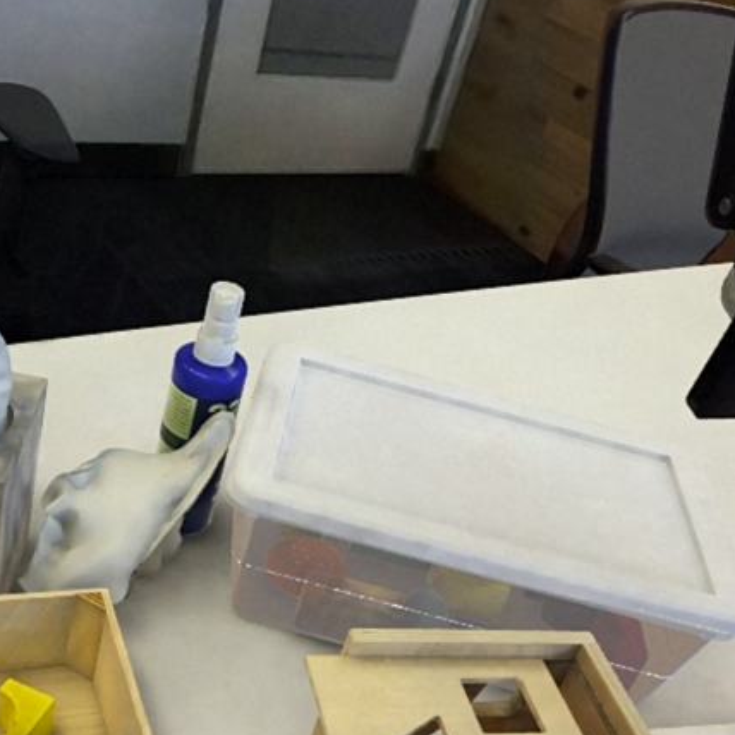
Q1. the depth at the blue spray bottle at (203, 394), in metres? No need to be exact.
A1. 0.71 m

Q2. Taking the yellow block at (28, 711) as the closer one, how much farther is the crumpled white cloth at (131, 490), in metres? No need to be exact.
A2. 0.13 m

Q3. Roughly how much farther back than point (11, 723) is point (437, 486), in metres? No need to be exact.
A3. 0.13 m

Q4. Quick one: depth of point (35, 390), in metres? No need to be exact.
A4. 0.65 m

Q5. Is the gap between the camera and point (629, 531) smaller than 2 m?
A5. Yep

